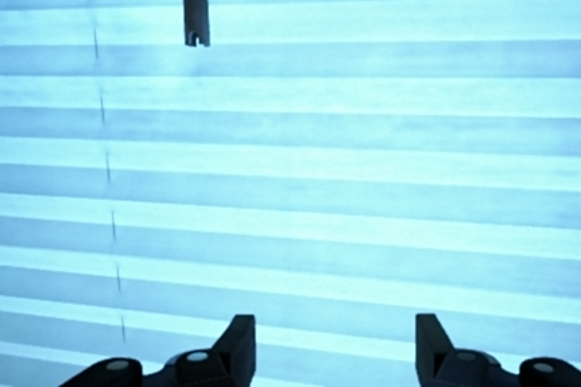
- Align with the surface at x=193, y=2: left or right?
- The surface at x=193, y=2 is positioned to the gripper's left.
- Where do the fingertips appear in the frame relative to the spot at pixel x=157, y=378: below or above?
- The fingertips appear above the spot at pixel x=157, y=378 in the frame.
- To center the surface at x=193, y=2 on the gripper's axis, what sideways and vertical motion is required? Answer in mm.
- The alignment correction needed for the surface at x=193, y=2 in gripper coordinates is 69 mm left and 141 mm up.
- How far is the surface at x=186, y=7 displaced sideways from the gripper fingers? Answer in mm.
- Measured left/right from the fingertips, the surface at x=186, y=7 sits 73 mm left.
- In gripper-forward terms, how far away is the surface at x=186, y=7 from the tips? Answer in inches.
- Ignoring sideways offset, the surface at x=186, y=7 is ahead of the fingertips along the tool axis by 2.4 in.
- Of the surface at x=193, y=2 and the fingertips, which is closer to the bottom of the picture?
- The fingertips are nearer the bottom of the picture than the surface at x=193, y=2.
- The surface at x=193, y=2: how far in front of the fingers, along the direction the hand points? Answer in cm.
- Along where the gripper points, the separation between its tips and the surface at x=193, y=2 is 6.0 cm.
